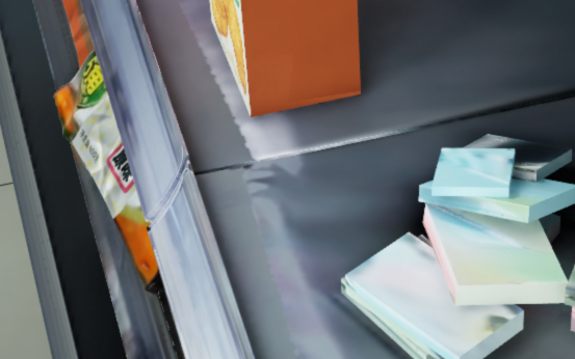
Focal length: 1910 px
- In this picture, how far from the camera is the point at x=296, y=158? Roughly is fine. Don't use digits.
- one hundred fourteen centimetres
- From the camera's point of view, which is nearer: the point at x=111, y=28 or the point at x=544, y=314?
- the point at x=544, y=314
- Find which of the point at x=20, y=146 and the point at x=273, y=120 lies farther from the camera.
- the point at x=20, y=146
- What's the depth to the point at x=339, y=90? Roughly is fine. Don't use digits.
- one hundred seventeen centimetres
